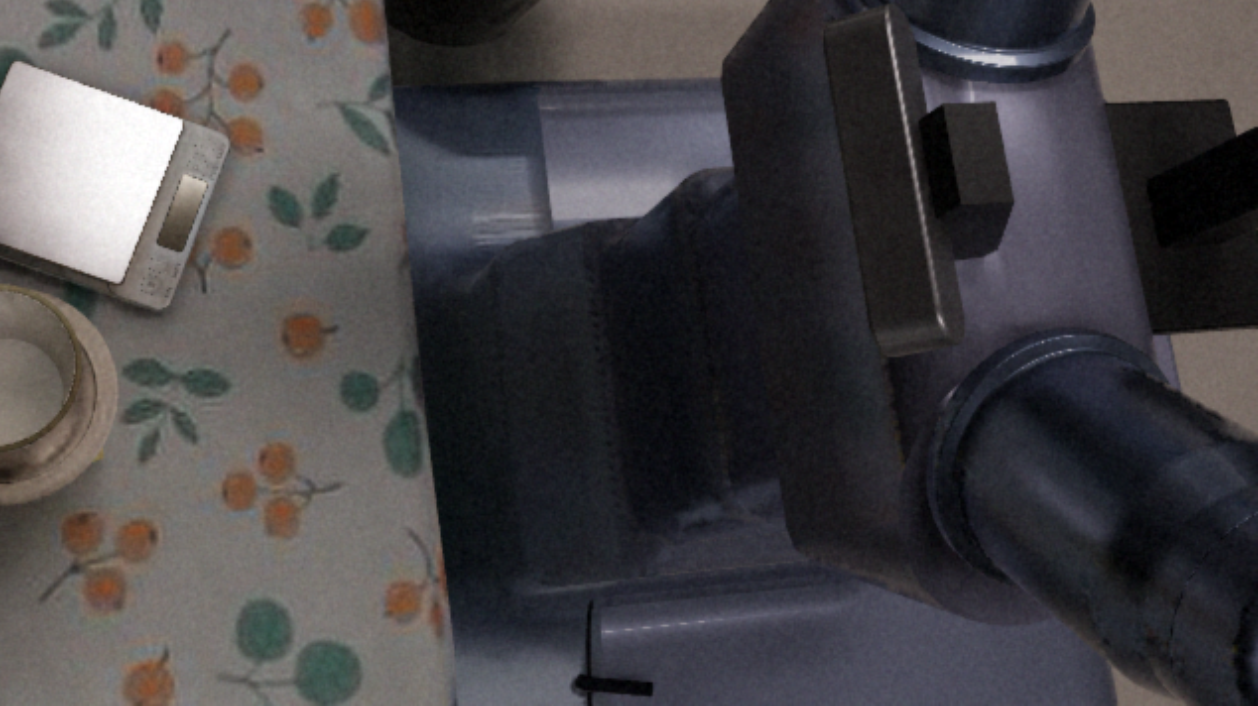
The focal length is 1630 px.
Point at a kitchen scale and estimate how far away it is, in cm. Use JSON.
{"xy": [133, 209], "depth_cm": 86.1}
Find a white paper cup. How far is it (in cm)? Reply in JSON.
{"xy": [24, 361], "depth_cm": 77.0}
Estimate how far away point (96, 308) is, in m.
0.860
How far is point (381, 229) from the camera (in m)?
0.905
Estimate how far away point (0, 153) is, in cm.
85.3
